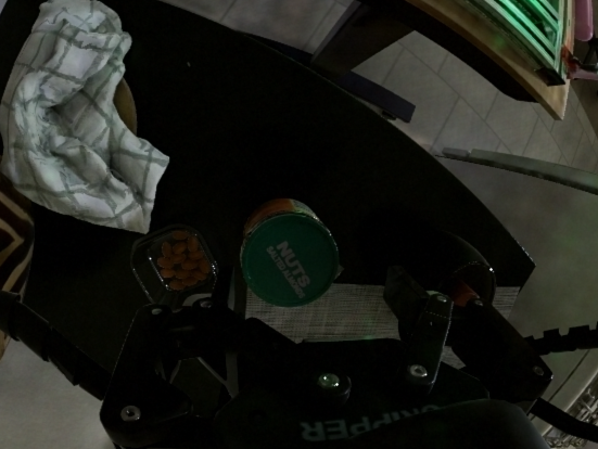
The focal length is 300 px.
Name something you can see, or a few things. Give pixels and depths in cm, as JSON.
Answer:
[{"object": "orange container", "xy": [272, 210], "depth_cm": 26.5}, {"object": "checked white cloth", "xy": [72, 175], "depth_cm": 21.3}, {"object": "green lid", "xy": [279, 270], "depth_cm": 25.9}]

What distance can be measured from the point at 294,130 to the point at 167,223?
16.8cm

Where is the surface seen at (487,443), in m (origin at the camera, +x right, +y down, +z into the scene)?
(0.029, 0.031, 0.030)

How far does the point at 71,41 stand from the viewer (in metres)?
0.160

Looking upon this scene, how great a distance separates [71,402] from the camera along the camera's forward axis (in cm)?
27.0

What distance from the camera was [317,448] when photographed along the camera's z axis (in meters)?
0.054

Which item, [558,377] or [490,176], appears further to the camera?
[490,176]

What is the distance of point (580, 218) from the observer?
439mm

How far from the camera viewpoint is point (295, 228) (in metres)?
0.252

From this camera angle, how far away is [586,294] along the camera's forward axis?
365 mm

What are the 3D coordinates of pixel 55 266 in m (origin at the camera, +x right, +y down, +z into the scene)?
(-0.314, 0.052, 0.293)

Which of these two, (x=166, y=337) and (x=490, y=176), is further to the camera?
(x=490, y=176)

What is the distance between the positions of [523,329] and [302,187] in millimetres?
539

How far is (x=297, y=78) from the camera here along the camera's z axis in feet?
0.921

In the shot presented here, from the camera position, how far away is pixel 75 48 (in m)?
0.168

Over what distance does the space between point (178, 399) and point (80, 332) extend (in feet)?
1.310

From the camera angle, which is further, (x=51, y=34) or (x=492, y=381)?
(x=51, y=34)

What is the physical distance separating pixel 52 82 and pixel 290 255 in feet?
0.883
